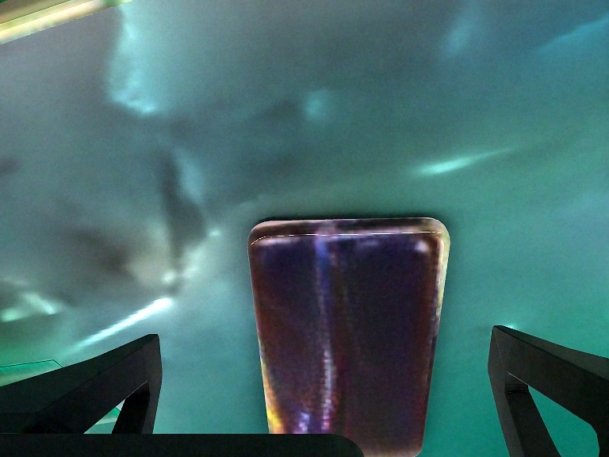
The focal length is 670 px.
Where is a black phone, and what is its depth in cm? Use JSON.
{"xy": [354, 283], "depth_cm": 24.2}
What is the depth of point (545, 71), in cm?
19.8
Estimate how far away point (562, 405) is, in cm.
13.4
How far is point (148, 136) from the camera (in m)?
0.21
